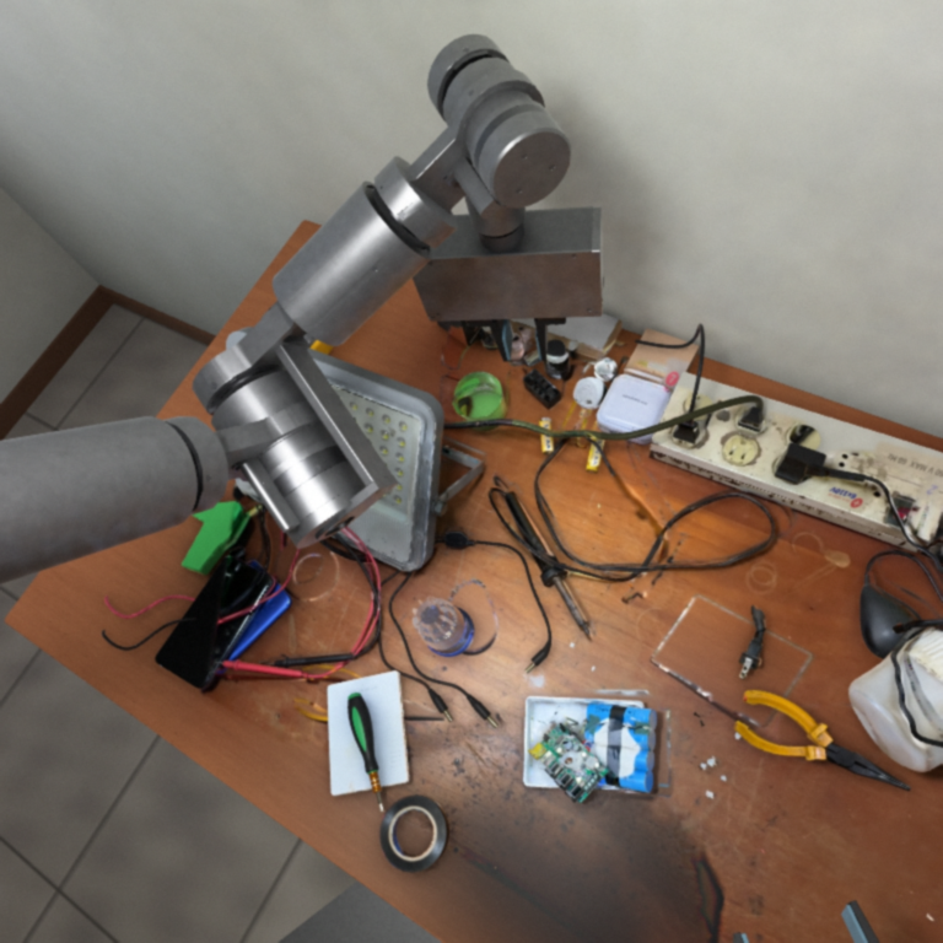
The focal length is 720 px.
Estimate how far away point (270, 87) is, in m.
0.854
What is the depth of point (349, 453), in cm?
47.7
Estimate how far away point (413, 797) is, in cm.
71.6
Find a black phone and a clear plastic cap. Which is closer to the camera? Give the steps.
Black phone: at (240, 599), depth: about 83.6 cm
Clear plastic cap: at (441, 625), depth: about 71.6 cm
Depths: 71.6 < 83.6
Closer: clear plastic cap
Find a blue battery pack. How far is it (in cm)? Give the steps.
Position in the image: (607, 729)
Opposite edges: (583, 744), (653, 749)
Span in the image = sqrt((653 - 583)^2 + (749 - 744)^2) = 70 px
Actual span: about 6.9 cm
Depth = focal length * actual span / span in the image = 720 * 6.9 / 70 = 71.0 cm
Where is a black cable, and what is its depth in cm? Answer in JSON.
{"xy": [671, 522], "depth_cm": 79.4}
